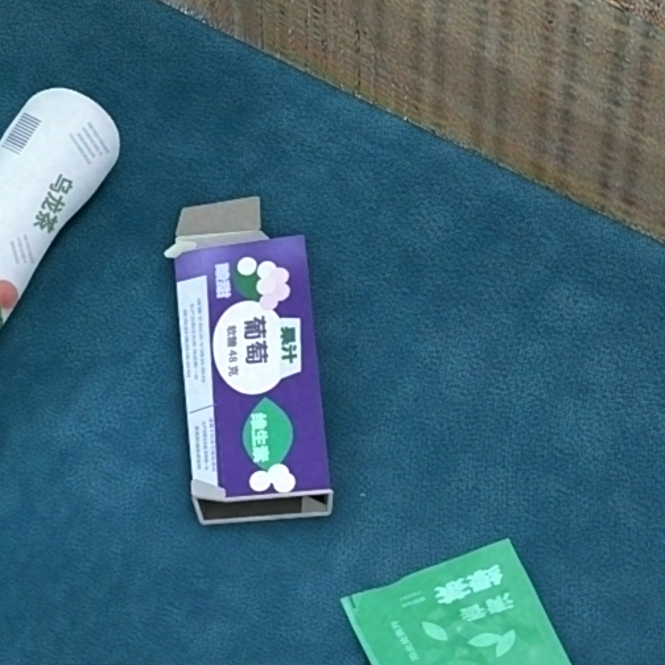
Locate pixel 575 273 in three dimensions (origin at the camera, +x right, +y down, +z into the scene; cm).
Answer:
(14.1, -3.4, 139.0)

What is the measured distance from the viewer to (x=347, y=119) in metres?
1.475

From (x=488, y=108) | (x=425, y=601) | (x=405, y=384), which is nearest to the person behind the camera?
(x=425, y=601)

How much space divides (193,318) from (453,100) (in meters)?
0.611

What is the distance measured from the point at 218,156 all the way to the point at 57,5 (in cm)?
17.4

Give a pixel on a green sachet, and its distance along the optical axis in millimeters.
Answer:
(441, 615), 1242 millimeters

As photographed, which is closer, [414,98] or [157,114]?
[157,114]

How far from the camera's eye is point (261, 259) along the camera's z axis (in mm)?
1375

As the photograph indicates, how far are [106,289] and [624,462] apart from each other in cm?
31.9

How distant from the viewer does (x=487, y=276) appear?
1.391 metres

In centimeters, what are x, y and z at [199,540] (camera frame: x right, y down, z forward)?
(-7.1, 11.1, 128.2)

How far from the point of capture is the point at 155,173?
1.452m

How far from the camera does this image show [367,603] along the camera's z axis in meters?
1.252

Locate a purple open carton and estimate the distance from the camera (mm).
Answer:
(243, 308), 1354 mm

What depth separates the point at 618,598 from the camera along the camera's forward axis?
124.9cm

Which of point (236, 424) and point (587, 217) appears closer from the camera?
point (236, 424)

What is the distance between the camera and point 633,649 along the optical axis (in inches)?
48.39

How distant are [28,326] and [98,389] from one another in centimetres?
6.4

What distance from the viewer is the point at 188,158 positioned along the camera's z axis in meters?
1.459
